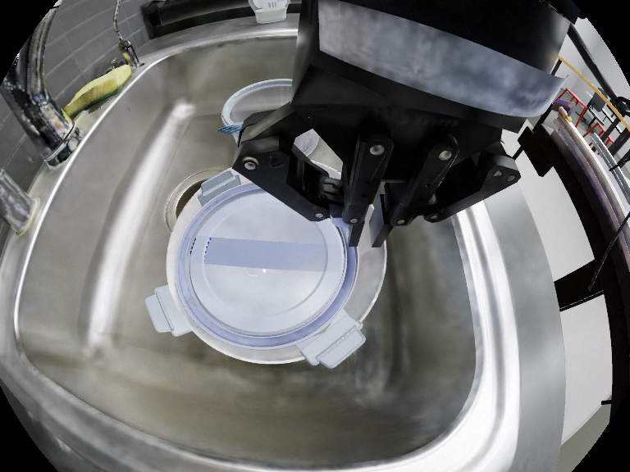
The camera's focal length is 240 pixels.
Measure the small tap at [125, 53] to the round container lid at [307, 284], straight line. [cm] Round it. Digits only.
46

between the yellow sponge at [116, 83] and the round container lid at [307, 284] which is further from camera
yellow sponge

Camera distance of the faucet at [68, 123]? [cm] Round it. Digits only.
15

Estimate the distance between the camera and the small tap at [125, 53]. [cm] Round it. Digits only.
23

